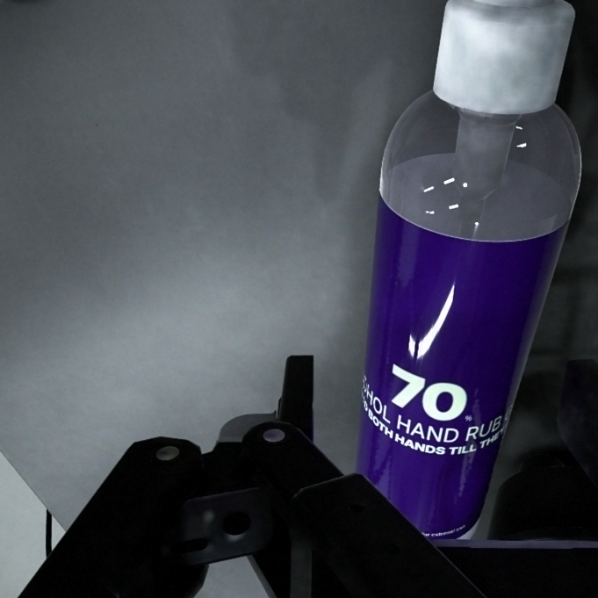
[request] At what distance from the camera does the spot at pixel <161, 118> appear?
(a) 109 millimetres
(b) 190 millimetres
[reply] b
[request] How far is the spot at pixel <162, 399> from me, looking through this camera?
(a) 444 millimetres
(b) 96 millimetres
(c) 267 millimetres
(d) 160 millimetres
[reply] c
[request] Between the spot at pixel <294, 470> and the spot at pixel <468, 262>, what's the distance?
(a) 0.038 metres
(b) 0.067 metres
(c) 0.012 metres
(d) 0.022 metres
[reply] b
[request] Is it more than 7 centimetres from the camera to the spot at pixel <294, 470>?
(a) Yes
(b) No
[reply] a
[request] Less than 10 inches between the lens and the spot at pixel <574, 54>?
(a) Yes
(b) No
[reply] a
